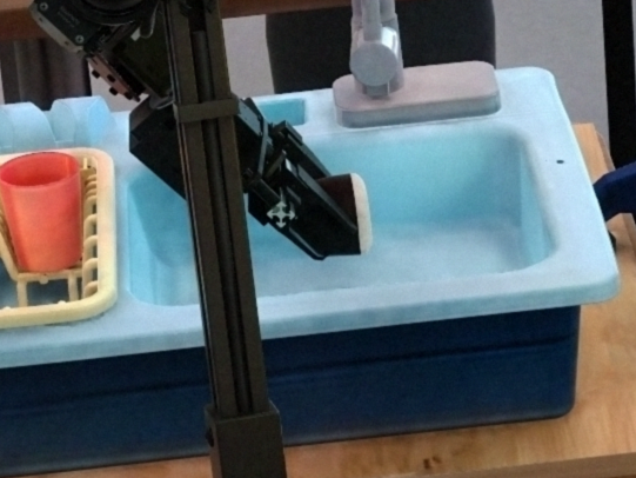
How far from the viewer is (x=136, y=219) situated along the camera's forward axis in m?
1.680

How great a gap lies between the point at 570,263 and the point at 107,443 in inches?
9.36

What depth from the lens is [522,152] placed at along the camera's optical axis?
5.516ft

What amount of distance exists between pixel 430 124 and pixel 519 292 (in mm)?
203

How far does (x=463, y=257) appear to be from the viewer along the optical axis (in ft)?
5.546

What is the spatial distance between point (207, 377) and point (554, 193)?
0.665 ft

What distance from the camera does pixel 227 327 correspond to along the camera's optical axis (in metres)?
1.318

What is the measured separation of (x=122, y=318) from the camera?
1541mm

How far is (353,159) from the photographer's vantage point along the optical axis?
1.708 metres

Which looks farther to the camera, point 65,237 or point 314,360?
point 65,237

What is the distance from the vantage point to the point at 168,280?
5.539 ft

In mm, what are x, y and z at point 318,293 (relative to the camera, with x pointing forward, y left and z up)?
(1546, 0, -26)

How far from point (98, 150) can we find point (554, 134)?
236 millimetres

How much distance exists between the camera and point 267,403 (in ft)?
4.340

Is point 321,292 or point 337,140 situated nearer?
point 321,292

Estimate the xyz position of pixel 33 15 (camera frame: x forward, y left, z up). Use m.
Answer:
(1.519, 0.132, 0.103)

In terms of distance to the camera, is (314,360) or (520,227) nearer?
(314,360)

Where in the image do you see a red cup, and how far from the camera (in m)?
(38, 243), 1.653 m
